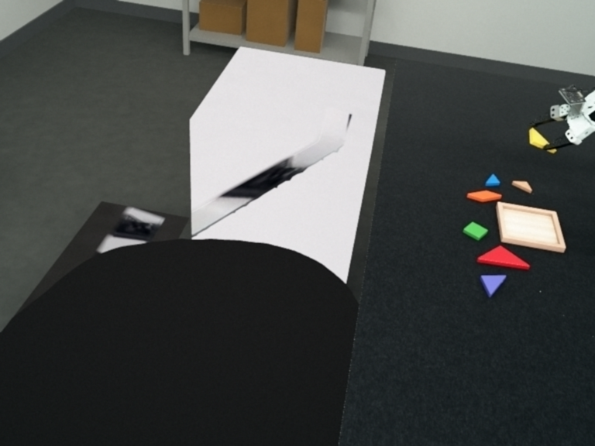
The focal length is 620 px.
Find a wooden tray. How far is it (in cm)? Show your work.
Pixel: (542, 230)
Opposite edges: (498, 221), (561, 232)
Span in the image = sqrt((561 - 498)^2 + (232 - 221)^2) = 64 px
Real span ≈ 12.6 cm
Distance = focal length * real span / span in the image = 620 * 12.6 / 64 = 122.1 cm
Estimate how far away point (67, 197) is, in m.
2.431
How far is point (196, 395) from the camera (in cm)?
108.4
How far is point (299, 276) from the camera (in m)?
1.339
